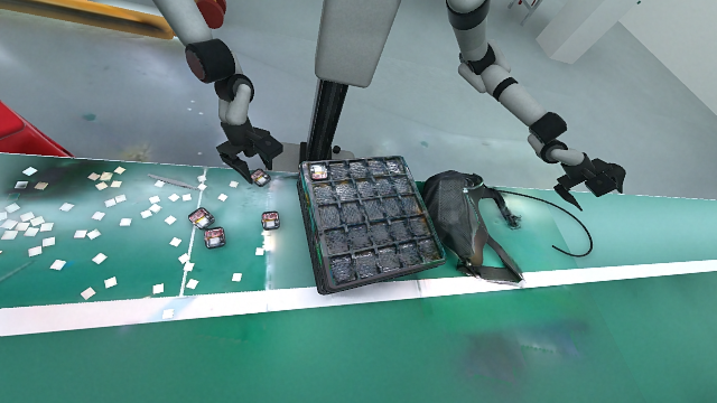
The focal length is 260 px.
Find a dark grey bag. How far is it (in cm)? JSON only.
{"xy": [463, 189], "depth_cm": 69.3}
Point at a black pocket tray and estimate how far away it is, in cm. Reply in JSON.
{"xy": [387, 219], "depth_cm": 56.7}
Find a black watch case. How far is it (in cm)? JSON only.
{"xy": [205, 218], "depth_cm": 56.7}
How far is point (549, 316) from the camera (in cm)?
70.4
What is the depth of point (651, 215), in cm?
107.8
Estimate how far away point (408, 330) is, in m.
0.581
